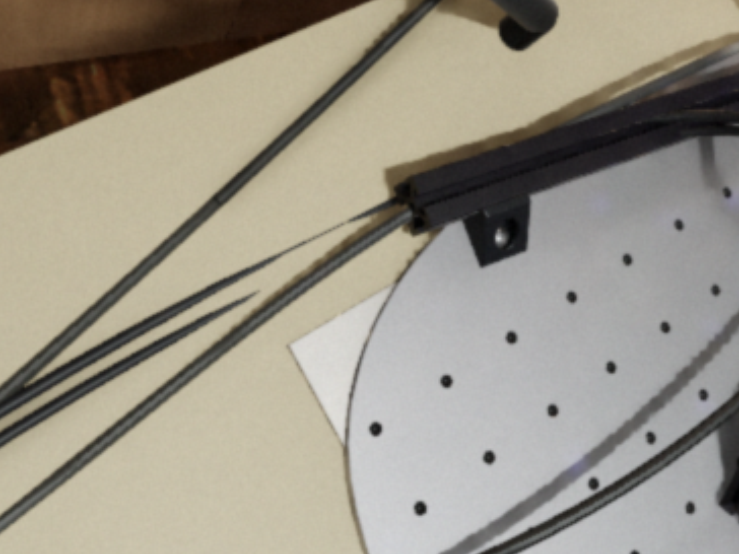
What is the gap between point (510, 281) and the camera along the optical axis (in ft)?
1.58

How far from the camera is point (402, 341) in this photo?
459mm

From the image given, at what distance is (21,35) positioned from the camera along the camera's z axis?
0.99 meters

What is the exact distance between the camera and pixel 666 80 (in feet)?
1.63

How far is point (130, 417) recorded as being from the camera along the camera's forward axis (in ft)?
1.38

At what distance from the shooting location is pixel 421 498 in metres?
0.45

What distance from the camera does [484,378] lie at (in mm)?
469

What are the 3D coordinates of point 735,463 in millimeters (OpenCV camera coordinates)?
(190, 97, 506)

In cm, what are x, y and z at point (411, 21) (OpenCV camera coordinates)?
(2.1, -12.6, 47.7)

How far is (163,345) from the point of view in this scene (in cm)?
43.2

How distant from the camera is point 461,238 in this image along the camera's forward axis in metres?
0.48
